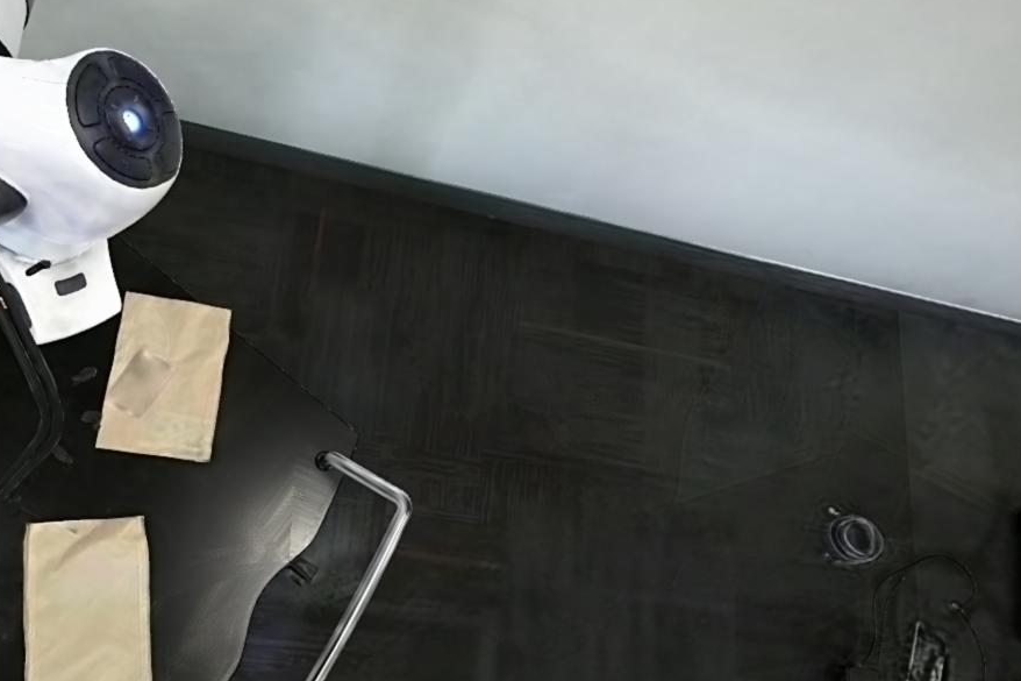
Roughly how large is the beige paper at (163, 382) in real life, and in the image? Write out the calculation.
Real span ≈ 16.3 cm
Edges: (152, 455), (177, 300)
Span in pixels = √((177 - 152)² + (455 - 300)²) = 157 px
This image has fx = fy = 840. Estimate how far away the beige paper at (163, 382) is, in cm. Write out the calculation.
Distance = focal length · real span / span in pixels = 840 · 16.3 / 157 = 87.2 cm
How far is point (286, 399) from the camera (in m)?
0.871
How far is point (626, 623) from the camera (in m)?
1.970
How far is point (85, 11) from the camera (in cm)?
156.5
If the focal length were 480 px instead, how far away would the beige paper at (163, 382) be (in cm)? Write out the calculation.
Distance = focal length · real span / span in pixels = 480 · 16.3 / 157 = 49.8 cm
